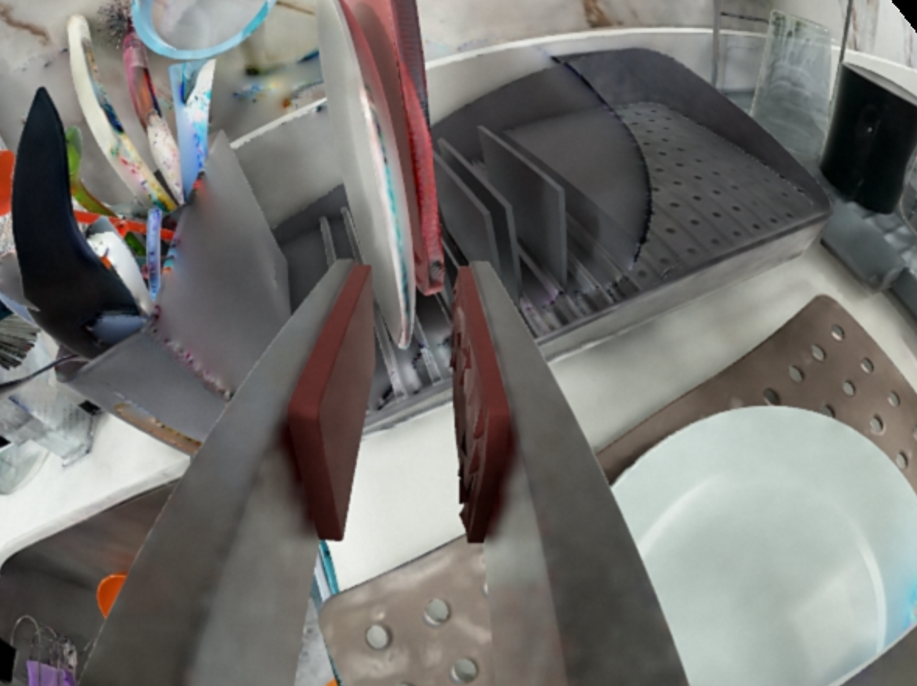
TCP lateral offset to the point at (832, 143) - right 33.4 cm
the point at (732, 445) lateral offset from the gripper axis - right 13.1 cm
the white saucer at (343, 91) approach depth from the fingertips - 17.6 cm
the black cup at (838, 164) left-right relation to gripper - right
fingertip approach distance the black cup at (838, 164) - 18.3 cm
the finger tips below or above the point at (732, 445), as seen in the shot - above
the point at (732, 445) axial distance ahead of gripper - 3.1 cm
